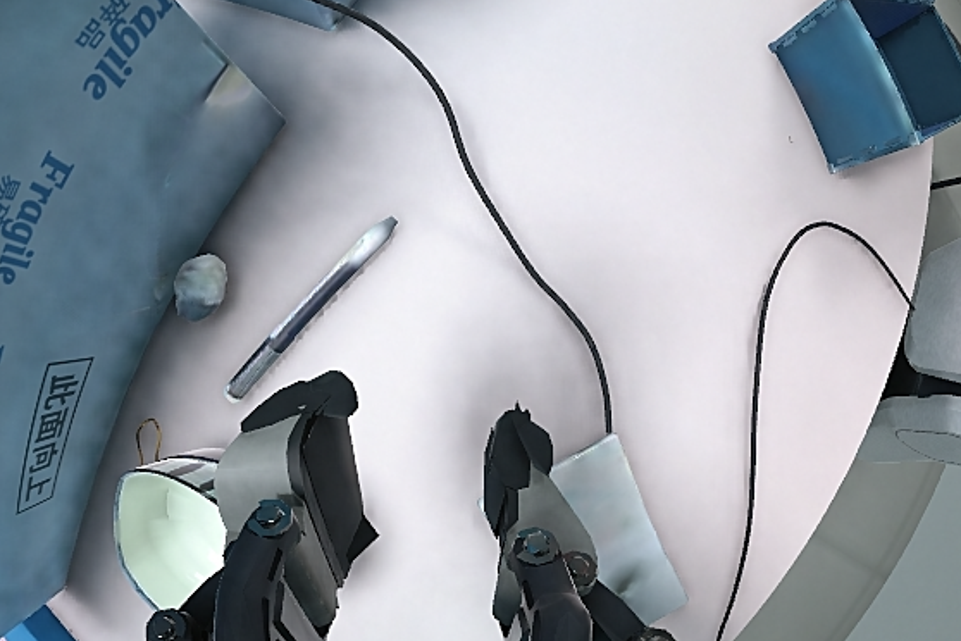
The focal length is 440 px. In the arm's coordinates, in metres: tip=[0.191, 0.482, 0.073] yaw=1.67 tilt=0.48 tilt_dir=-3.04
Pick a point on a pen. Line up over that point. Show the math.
Pen: at (350, 259)
Where the gripper would land: (436, 373)
Gap right in the picture ≈ -0.045 m
Gap up in the picture ≈ 0.061 m
Picture right, in the arm's axes = (cos(yaw), sin(yaw)) = (cos(1.67), sin(1.67)) = (-0.099, 0.995)
Picture up, in the arm's axes = (-sin(yaw), cos(yaw)) = (-0.995, -0.099)
Move = gap right * picture right + gap up * picture up = -0.045 * (-0.099, 0.995) + 0.061 * (-0.995, -0.099) = (-0.056, -0.051) m
Goal = tip + move = (0.191, 0.482) + (-0.056, -0.051) = (0.135, 0.431) m
Length of the move = sqrt((-0.056)^2 + (-0.051)^2) = 0.076 m
Already lined up (within 0.02 m)? 0.076 >= 0.02, so no
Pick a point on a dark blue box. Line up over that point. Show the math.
Dark blue box: at (891, 100)
Where the gripper would land: (436, 373)
Gap right in the picture ≈ 0.281 m
Gap up in the picture ≈ 0.169 m
Picture right, in the arm's axes = (cos(yaw), sin(yaw)) = (cos(1.67), sin(1.67)) = (-0.099, 0.995)
Picture up, in the arm's axes = (-sin(yaw), cos(yaw)) = (-0.995, -0.099)
Move = gap right * picture right + gap up * picture up = 0.281 * (-0.099, 0.995) + 0.169 * (-0.995, -0.099) = (-0.196, 0.263) m
Goal = tip + move = (0.191, 0.482) + (-0.196, 0.263) = (-0.005, 0.745) m
Length of the move = sqrt((-0.196)^2 + 0.263^2) = 0.328 m
Already lined up (within 0.02 m)? 0.328 >= 0.02, so no
